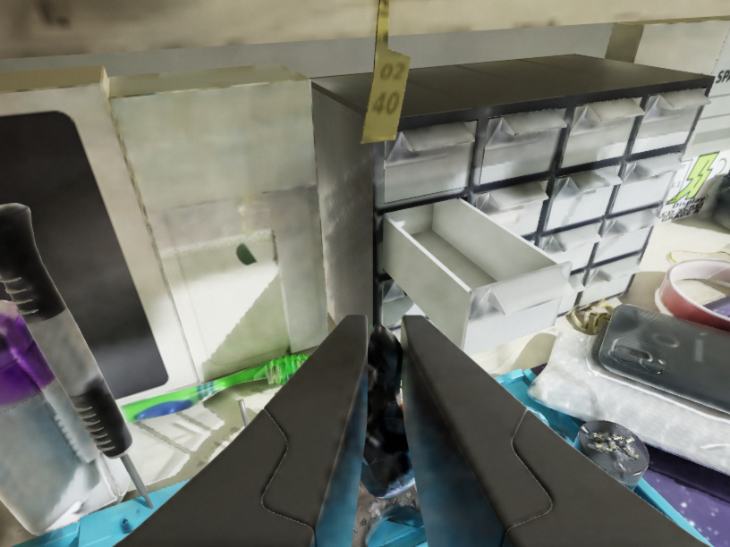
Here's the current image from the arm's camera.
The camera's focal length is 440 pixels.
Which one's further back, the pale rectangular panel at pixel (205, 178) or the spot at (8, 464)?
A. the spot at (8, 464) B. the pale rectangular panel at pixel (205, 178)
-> B. the pale rectangular panel at pixel (205, 178)
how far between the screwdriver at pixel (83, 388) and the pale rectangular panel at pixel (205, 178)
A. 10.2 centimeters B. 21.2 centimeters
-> A. 10.2 centimeters
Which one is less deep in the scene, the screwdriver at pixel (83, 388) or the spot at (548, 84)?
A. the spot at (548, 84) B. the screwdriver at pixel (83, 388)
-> B. the screwdriver at pixel (83, 388)
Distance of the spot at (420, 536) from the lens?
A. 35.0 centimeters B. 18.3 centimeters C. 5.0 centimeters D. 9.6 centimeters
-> B. 18.3 centimeters
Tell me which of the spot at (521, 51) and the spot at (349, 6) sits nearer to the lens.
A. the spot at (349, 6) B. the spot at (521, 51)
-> A. the spot at (349, 6)
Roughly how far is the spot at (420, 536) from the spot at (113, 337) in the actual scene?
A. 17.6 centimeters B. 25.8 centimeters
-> A. 17.6 centimeters
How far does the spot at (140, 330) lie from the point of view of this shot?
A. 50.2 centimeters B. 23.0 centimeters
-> B. 23.0 centimeters
